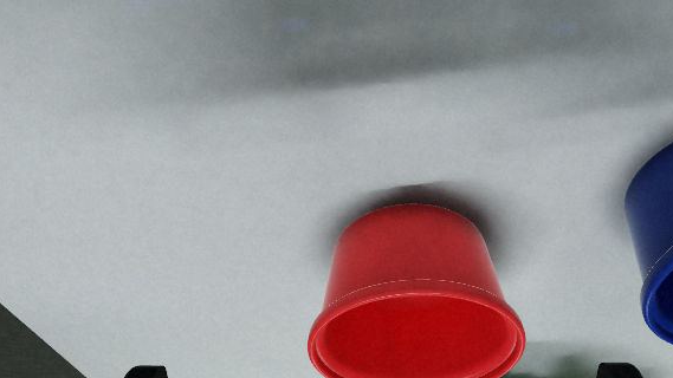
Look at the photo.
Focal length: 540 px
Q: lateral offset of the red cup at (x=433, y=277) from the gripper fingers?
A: Right 16 mm.
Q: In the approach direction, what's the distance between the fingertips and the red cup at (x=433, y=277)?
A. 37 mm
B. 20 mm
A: A
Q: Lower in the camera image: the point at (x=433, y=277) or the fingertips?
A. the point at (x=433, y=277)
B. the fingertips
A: B
